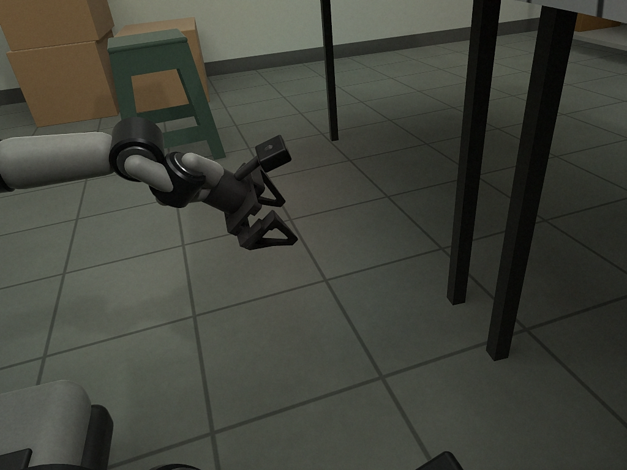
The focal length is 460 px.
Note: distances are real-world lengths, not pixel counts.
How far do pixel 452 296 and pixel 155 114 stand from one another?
5.176 feet

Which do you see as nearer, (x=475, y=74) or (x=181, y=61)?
(x=475, y=74)

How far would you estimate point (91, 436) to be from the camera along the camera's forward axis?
709 millimetres

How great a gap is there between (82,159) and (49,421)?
1.210 ft

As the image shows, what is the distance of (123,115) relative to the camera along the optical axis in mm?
1692

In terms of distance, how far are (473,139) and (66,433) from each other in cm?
78.9

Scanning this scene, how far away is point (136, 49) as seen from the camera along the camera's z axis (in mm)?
1625

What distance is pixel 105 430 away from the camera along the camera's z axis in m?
0.735

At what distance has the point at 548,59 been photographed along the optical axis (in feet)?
1.944

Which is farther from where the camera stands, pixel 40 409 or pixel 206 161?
pixel 40 409

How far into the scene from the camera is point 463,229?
3.044ft

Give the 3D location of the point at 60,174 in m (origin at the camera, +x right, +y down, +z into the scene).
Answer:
(-0.300, -0.071, 0.547)

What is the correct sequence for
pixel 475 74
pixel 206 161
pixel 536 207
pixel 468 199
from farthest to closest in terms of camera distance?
pixel 468 199, pixel 475 74, pixel 536 207, pixel 206 161

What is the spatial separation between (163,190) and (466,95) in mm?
543

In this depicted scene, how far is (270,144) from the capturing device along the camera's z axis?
2.082 feet

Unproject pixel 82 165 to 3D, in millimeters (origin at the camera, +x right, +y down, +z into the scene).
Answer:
(-274, -82, 547)

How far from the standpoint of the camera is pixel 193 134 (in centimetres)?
180.2

